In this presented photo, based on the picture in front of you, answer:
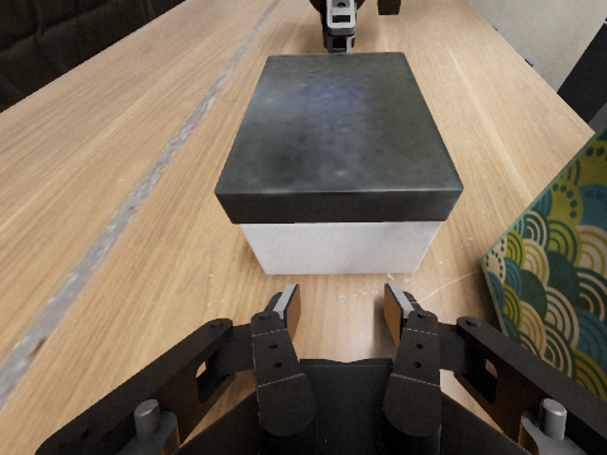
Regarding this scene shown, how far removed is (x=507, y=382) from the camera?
0.07 meters

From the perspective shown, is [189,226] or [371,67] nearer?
[371,67]

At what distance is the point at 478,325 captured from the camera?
0.291ft

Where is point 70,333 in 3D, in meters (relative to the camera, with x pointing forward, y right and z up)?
(0.180, -0.144, -0.067)

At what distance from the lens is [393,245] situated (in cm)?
14.1

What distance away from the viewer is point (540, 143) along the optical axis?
23.1cm

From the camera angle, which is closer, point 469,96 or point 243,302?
point 243,302

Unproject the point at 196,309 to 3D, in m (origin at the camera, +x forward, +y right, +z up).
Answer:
(0.177, -0.068, -0.055)

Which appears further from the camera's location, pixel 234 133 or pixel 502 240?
pixel 234 133

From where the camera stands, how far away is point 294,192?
0.11 meters

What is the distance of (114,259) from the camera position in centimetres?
21.2

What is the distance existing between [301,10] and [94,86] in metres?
0.47

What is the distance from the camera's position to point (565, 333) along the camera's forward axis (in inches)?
3.66

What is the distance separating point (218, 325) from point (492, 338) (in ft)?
0.34

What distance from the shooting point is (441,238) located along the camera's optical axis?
0.18m

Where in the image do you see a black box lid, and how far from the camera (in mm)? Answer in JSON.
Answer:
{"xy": [301, 161], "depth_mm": 124}

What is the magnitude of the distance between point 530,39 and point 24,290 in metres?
1.35

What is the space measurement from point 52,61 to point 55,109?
140 millimetres
